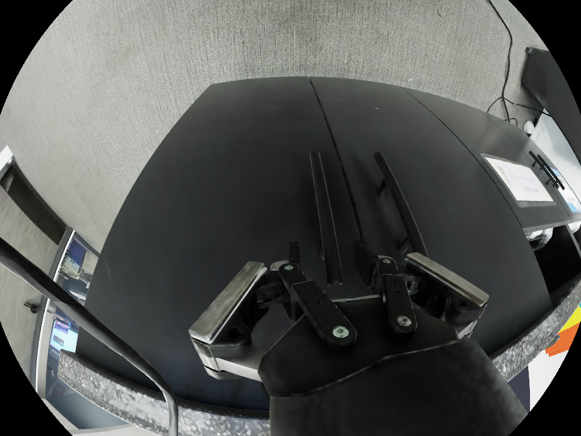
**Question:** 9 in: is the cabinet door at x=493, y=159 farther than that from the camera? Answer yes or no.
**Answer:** Yes

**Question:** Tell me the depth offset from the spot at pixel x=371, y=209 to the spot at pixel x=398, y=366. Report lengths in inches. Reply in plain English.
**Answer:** Looks like -7.5 in.

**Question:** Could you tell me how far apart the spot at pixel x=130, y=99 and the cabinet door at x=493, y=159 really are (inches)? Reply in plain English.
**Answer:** It comes to 48.3 in.

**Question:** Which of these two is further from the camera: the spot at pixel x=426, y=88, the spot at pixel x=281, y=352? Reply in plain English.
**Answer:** The spot at pixel x=426, y=88 lies farther out.

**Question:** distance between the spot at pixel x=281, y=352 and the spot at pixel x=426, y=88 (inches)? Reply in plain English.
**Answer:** Close to 38.3 in.

